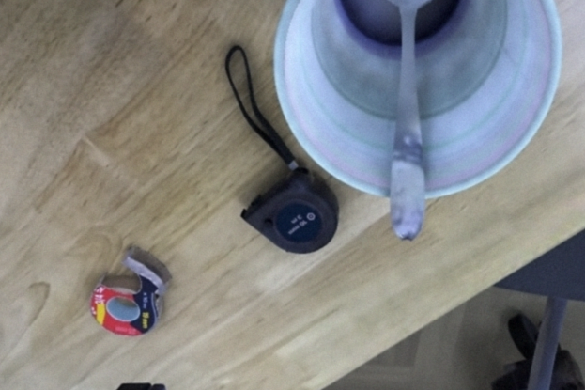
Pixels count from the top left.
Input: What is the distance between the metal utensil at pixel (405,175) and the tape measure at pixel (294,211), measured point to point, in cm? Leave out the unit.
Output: 25.9
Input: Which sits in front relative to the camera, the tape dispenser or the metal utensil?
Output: metal utensil
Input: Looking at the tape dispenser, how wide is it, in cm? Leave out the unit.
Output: 6.0
